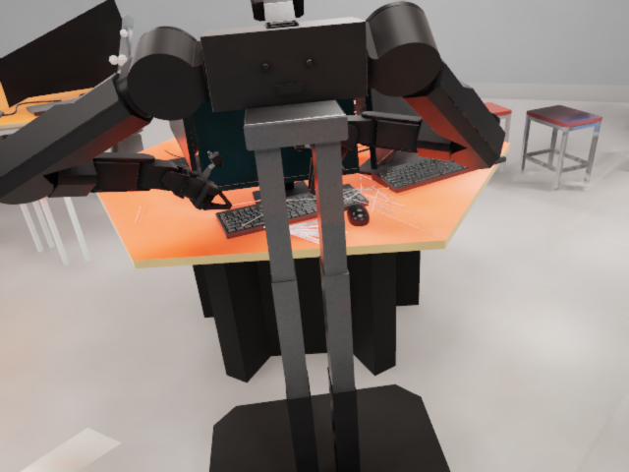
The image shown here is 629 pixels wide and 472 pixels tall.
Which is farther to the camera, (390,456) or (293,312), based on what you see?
(390,456)

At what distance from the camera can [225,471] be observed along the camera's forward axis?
126.2cm

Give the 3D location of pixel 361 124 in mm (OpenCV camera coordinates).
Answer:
(112, -268, 1177)

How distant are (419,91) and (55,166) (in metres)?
0.668

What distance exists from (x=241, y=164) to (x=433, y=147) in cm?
58.5

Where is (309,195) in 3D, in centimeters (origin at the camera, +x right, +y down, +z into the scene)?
(-1.7, -12.5, 150.4)

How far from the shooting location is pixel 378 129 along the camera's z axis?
1175 millimetres

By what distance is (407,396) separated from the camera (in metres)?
1.434

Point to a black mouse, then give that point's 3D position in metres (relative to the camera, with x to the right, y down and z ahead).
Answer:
(354, 215), at (0.109, -0.055, 1.344)

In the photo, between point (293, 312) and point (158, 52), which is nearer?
point (158, 52)

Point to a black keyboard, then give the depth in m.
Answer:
(229, 220), 1.388 m

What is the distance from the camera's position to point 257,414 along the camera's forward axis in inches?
55.83

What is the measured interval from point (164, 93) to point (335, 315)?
48.8 centimetres

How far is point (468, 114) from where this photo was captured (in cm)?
96.8

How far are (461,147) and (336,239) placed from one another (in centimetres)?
42.4

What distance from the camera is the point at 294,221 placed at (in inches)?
54.70

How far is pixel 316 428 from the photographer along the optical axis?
135.9 cm

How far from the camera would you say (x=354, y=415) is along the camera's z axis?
1038 mm

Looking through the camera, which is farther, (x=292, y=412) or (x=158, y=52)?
(x=292, y=412)
